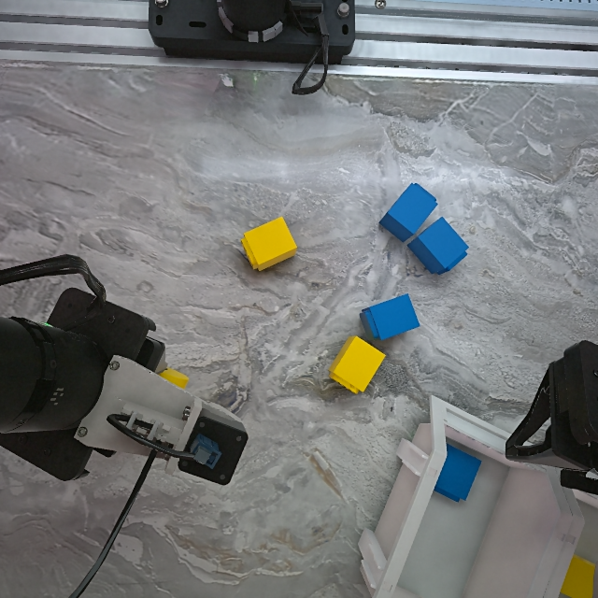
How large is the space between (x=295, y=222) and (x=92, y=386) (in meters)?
0.247

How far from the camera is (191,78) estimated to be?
419 mm

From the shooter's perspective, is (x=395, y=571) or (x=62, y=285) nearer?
(x=395, y=571)

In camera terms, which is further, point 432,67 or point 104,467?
point 432,67

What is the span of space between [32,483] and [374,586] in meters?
0.303

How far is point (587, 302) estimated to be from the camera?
42.4cm

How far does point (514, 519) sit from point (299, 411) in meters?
0.209

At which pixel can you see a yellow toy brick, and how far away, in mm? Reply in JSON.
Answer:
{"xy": [359, 362], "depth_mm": 368}

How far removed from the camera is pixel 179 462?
22.3 cm

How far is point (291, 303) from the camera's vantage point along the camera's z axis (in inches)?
15.81

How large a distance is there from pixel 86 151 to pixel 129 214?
0.076 meters

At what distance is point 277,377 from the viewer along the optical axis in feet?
1.289

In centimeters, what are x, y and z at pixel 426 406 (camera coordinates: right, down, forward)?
(12.4, 10.5, 40.1)

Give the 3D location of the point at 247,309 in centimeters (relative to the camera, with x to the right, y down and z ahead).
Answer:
(-5.0, 1.0, 39.8)

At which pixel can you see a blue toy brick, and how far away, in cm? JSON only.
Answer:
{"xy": [439, 256], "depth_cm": 38.4}

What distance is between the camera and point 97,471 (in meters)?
0.372

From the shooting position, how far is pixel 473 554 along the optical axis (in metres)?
0.385

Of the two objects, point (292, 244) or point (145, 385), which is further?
point (292, 244)

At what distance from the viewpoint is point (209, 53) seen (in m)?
0.422
